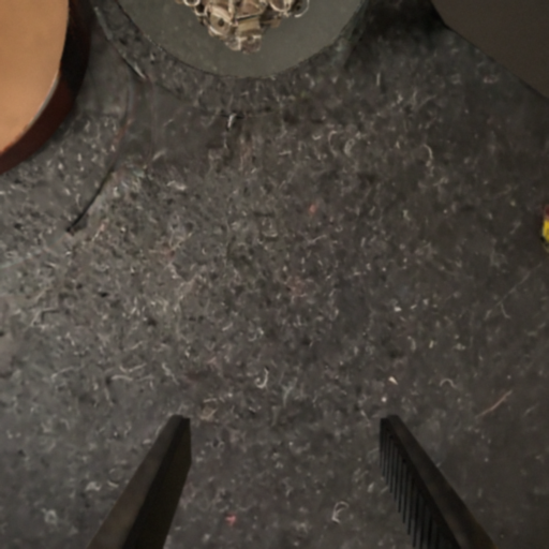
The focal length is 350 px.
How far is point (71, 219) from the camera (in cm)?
27.1
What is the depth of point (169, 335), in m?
0.30
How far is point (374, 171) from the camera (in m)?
0.28
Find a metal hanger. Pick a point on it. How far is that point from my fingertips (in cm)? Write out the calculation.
Where the fingertips would meet: at (284, 421), depth: about 15.2 cm
Metal hanger: at (226, 12), depth: about 22.7 cm
Ahead = object depth - fingertip depth = 22.7 - 15.2 = 7.5 cm
Right of the fingertips: about -3.5 cm
Down from the fingertips: about -23.4 cm
Total distance = sqrt(ahead^2 + right^2 + down^2) = sqrt(7.5^2 + (-3.5)^2 + (-23.4)^2) = 24.8 cm
